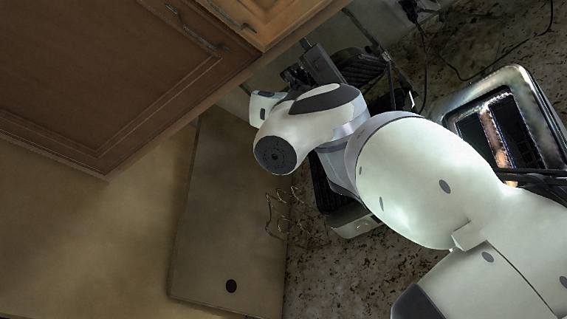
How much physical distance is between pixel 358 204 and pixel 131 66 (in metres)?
0.56

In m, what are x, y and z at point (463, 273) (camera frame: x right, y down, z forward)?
(0.140, 0.089, 0.371)

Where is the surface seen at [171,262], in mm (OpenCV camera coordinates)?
(-235, 217, 1002)

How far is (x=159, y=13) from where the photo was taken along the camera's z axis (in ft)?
2.15

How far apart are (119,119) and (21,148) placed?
0.21 meters

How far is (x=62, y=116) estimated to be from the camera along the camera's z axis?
0.81 m

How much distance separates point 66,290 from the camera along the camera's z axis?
81.7 centimetres

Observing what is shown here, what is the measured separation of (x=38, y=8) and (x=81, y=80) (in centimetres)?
13.5

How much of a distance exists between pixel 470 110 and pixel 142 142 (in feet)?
1.92

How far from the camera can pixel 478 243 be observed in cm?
37.9

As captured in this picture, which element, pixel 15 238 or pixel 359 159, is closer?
pixel 359 159

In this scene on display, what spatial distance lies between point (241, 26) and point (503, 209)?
0.43 meters

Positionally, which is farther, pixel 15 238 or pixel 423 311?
pixel 15 238

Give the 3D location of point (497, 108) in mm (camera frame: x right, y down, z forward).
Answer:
(365, -86, 813)

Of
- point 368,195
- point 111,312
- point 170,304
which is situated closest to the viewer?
point 368,195

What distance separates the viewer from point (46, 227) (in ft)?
2.77

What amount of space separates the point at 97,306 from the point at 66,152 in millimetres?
283

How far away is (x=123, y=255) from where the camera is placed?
93.8 centimetres

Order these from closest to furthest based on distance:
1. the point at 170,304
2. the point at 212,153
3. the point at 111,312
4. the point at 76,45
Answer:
1. the point at 76,45
2. the point at 111,312
3. the point at 170,304
4. the point at 212,153

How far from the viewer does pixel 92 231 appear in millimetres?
909

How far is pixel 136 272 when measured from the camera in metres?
0.94

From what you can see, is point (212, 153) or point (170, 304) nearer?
point (170, 304)

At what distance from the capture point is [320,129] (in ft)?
2.25
